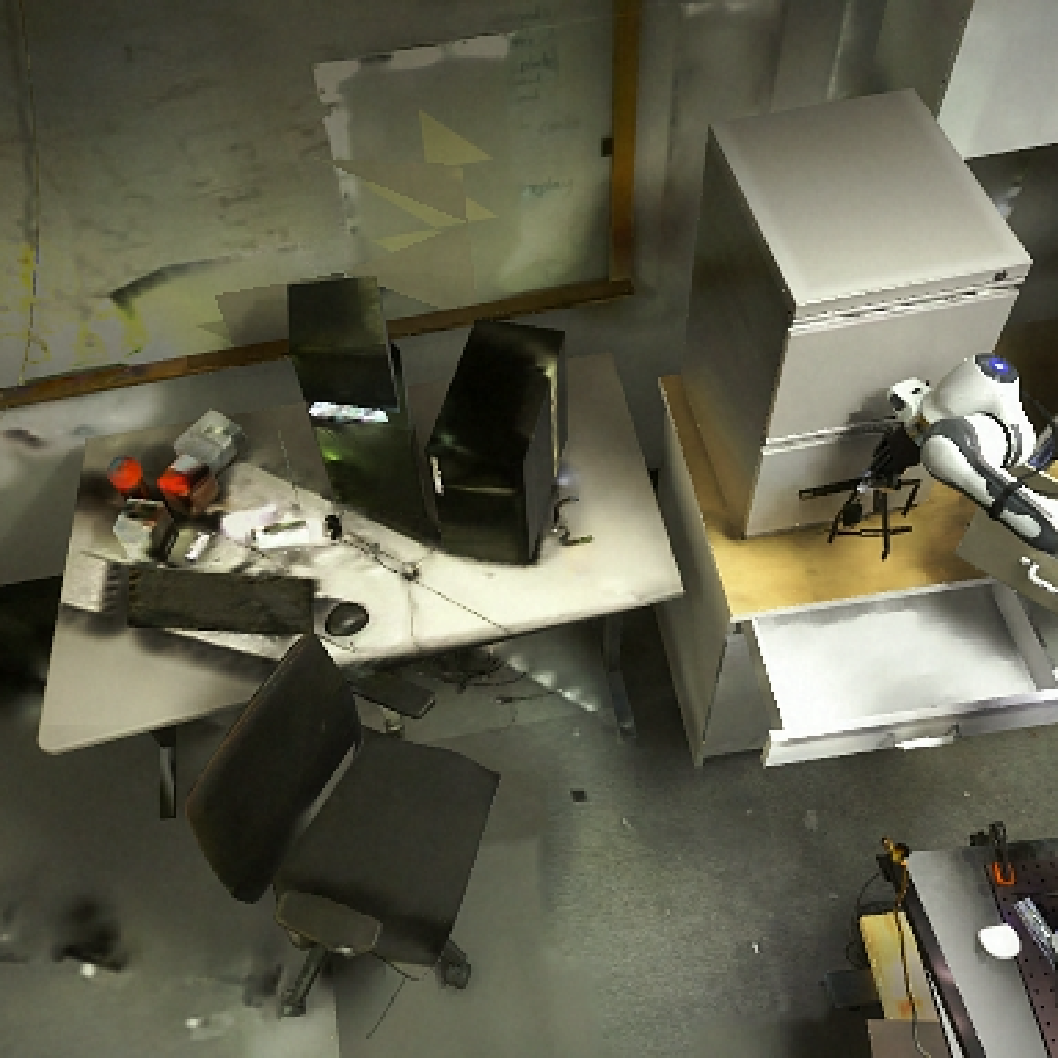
Q1. How long is the keyboard in reality? Give it in m.
A1. ~0.43 m

